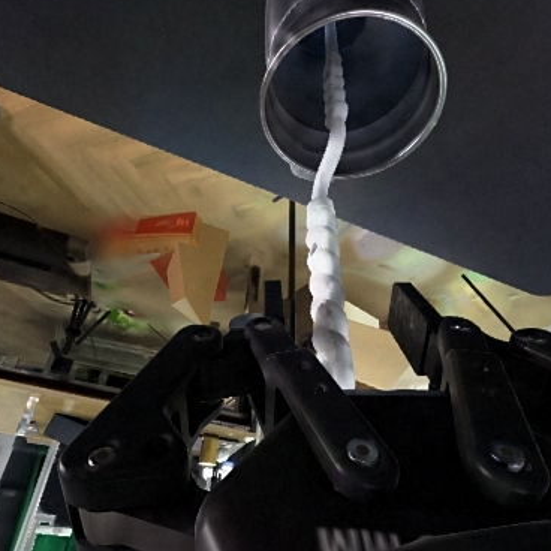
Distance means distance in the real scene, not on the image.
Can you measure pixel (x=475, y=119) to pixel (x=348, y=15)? 0.352 metres
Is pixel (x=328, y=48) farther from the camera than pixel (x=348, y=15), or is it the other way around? Pixel (x=328, y=48)
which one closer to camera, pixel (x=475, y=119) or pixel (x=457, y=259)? Pixel (x=475, y=119)
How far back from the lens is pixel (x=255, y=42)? 0.383 metres
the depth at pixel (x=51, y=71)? 0.411 metres
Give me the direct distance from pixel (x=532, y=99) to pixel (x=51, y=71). 0.504 metres
